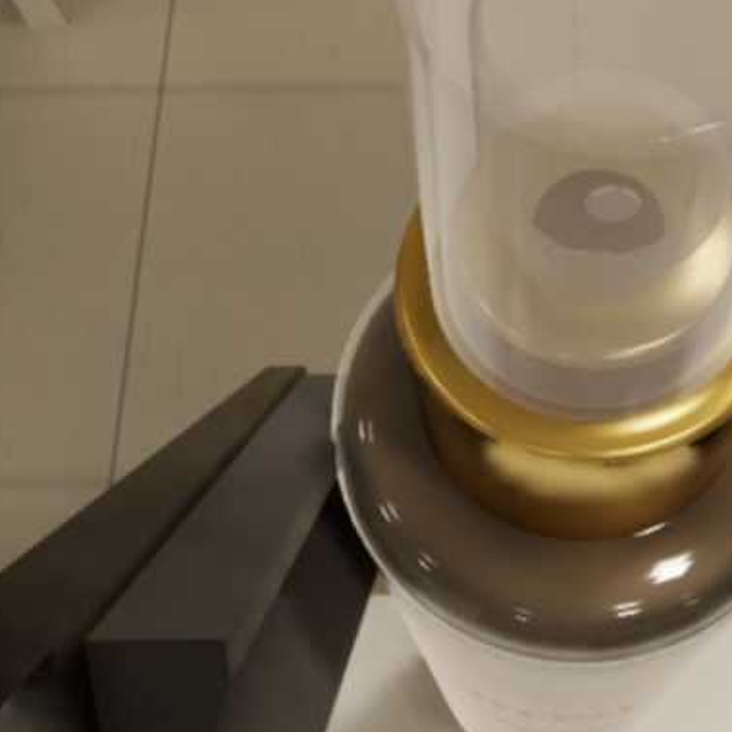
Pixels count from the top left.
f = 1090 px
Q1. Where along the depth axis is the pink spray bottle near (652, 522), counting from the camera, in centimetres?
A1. Roughly 7.9 centimetres.

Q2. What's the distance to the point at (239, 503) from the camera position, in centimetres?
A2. It's roughly 7.9 centimetres from the lens.

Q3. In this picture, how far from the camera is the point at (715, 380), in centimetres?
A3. Somewhere near 6.7 centimetres.

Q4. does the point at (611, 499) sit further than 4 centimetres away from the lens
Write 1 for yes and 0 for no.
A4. 1

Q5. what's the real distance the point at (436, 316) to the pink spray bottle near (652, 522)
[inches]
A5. They're about 0.9 inches apart.

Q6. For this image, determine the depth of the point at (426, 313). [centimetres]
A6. Around 7.2 centimetres.

